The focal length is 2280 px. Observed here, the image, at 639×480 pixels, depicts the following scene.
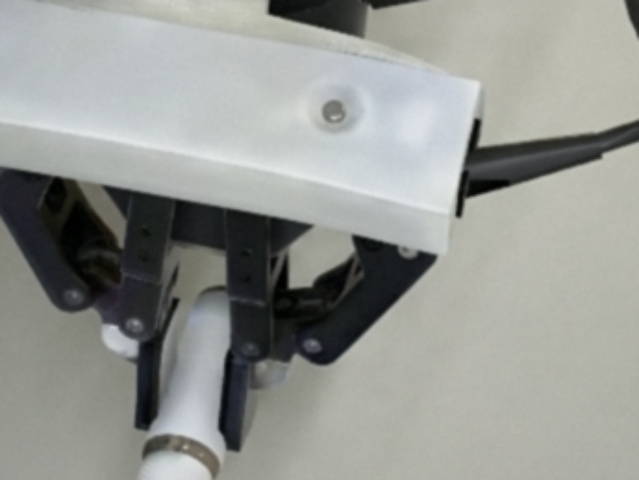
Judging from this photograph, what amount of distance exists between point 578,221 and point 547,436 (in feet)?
0.352

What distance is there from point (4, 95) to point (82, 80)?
18 millimetres

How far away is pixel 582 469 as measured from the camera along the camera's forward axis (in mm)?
834

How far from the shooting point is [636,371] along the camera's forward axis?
864 mm

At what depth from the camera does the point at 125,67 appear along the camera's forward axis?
518 mm

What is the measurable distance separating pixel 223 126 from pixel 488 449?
13.92 inches

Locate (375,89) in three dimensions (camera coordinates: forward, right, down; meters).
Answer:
(0.515, 0.013, -0.034)

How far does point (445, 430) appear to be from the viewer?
2.763 feet

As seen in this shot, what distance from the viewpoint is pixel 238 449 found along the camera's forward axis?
2.244ft

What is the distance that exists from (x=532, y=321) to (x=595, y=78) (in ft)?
0.448

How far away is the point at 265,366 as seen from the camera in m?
0.665

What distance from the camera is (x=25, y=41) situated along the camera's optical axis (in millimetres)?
521

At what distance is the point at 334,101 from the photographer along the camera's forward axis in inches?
20.30

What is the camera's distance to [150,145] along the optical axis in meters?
0.507

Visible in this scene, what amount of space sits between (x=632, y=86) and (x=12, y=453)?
0.312m

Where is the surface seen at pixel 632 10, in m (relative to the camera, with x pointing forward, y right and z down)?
(0.542, 0.075, -0.055)

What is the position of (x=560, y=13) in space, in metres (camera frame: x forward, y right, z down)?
(0.988, 0.105, -0.099)
